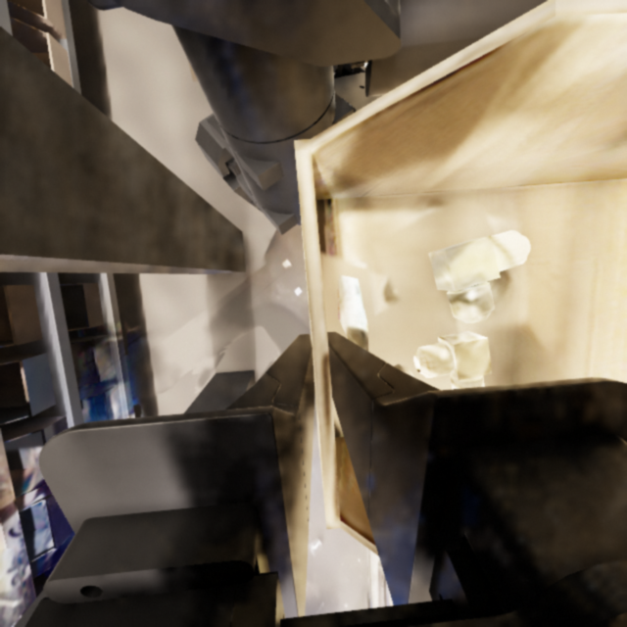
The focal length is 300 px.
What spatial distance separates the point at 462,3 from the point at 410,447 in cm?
12.3

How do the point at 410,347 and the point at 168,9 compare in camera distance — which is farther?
the point at 410,347

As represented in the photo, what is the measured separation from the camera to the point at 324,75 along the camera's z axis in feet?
0.396

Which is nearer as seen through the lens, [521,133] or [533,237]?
[521,133]

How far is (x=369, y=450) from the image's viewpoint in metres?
0.067

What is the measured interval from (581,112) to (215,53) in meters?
0.110

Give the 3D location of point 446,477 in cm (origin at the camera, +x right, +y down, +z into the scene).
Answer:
(1.9, 2.3, 4.3)

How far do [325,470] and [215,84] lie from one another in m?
0.144

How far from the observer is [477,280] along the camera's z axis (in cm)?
13.5

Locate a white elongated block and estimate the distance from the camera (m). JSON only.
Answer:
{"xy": [347, 298], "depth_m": 0.149}

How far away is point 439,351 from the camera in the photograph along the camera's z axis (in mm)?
145

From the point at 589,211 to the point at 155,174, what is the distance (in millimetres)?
437

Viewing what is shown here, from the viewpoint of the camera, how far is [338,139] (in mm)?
86

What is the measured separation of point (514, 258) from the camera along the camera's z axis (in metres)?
0.136

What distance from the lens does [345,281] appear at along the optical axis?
0.149 m

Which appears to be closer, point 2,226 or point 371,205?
point 371,205

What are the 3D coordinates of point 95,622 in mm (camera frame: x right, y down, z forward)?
(-25, 35, 35)

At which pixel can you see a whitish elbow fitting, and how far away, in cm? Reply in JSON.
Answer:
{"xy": [504, 251], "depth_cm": 13.5}

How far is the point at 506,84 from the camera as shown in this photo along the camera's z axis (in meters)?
0.067
